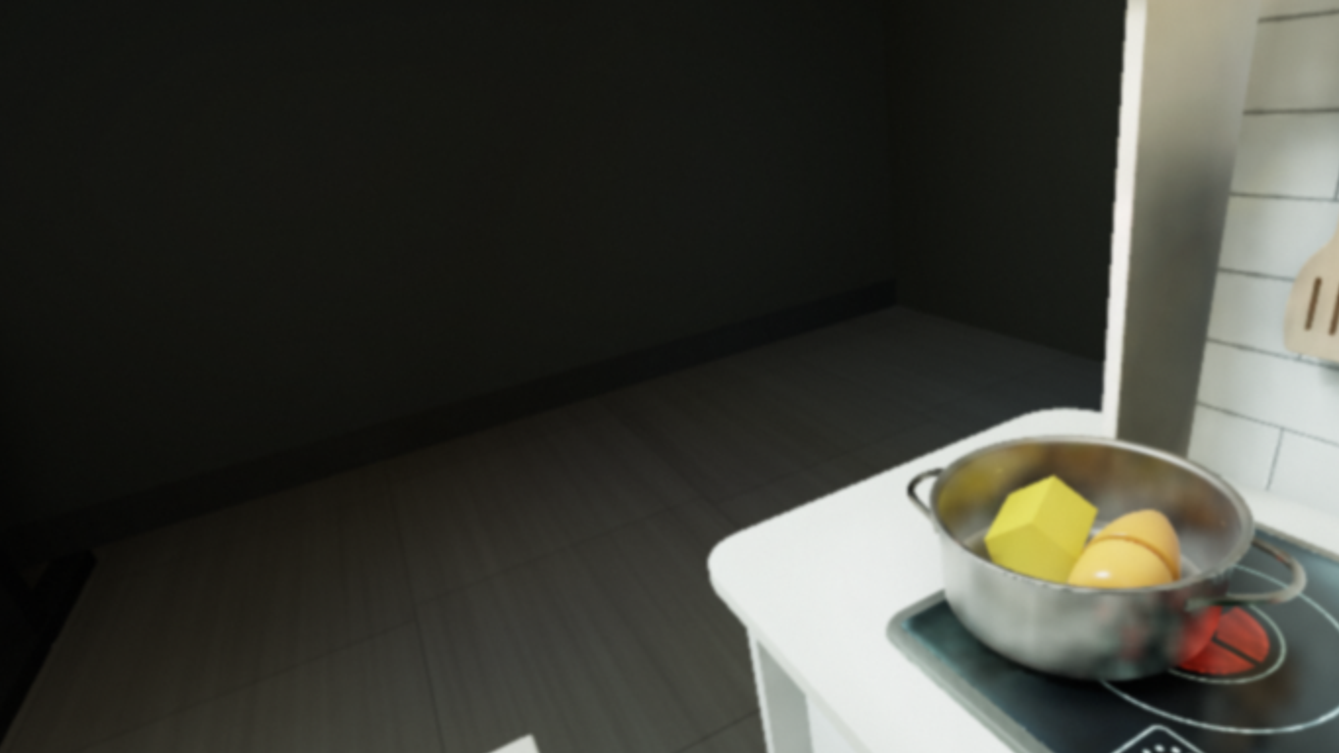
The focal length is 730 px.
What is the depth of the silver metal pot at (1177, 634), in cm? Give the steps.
Actual size ≈ 12.3 cm
Edge pixels: (951, 605), (1240, 495)
Apparent size = √((1240 − 951)² + (605 − 495)²) = 309 px
Distance from the camera = focal length × actual size / apparent size = 730 × 12.3 / 309 = 29.1 cm
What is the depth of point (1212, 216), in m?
0.36
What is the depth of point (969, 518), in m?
0.36
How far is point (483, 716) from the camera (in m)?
1.08
